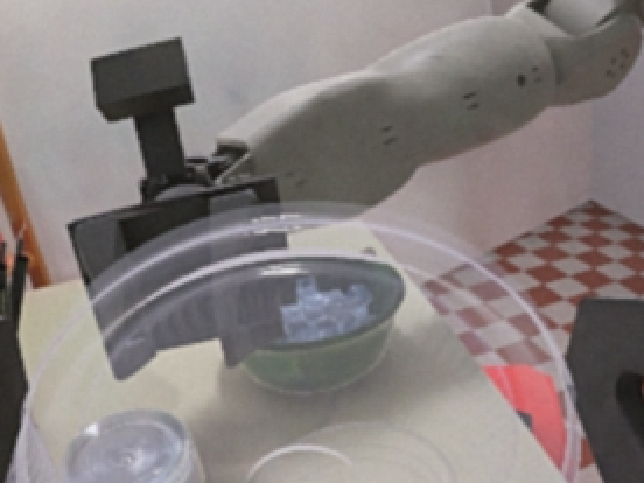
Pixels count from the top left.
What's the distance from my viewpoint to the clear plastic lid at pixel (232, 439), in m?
0.082 metres
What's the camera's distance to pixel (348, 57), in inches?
67.6 inches
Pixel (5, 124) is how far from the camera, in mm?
1184 millimetres
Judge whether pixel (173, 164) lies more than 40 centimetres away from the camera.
no
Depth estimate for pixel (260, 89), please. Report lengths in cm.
157.0 centimetres
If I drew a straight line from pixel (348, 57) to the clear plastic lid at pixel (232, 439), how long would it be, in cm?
175.9 centimetres
